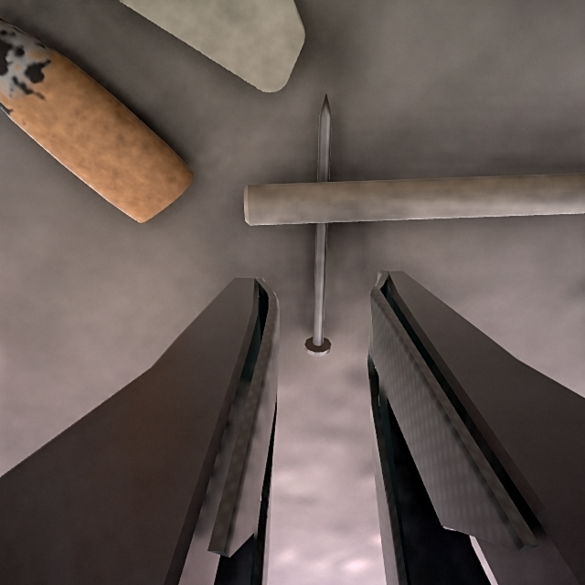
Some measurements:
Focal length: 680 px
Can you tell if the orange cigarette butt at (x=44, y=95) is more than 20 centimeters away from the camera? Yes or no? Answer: no
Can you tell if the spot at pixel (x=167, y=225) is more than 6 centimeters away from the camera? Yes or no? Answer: yes
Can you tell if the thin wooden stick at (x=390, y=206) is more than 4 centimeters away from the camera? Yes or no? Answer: yes
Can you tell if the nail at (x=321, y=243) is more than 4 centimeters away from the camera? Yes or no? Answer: yes
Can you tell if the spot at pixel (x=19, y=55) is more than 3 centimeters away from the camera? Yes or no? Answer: yes
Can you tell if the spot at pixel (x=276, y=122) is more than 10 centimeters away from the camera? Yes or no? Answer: no
